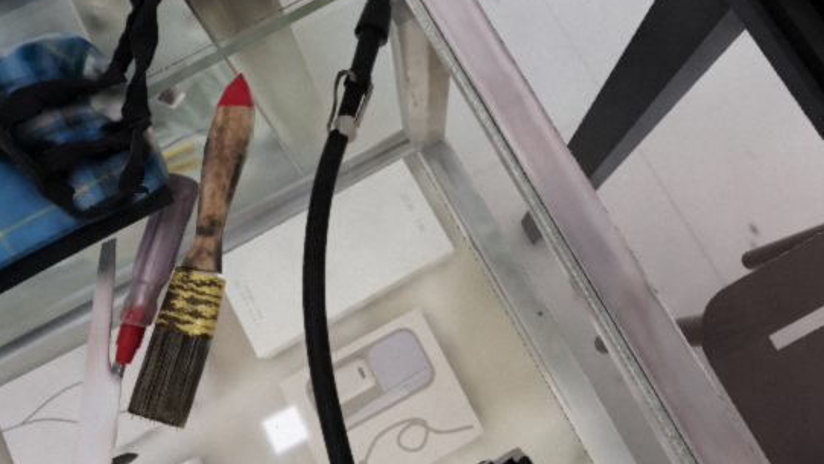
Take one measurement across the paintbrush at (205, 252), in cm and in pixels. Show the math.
Actual span ≈ 14.8 cm
Opposite edges: (156, 421), (252, 93)
Span in pixels = √((252 - 156)² + (421 - 93)²) = 342 px
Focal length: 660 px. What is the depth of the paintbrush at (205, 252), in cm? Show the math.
Depth = focal length × actual span / span in pixels = 660 × 14.8 / 342 = 28.6 cm
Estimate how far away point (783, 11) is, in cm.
29.8
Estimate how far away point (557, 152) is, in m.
0.310
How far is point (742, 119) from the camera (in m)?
1.096
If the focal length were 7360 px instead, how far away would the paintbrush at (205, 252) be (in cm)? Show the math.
Depth = focal length × actual span / span in pixels = 7360 × 14.8 / 342 = 318.5 cm
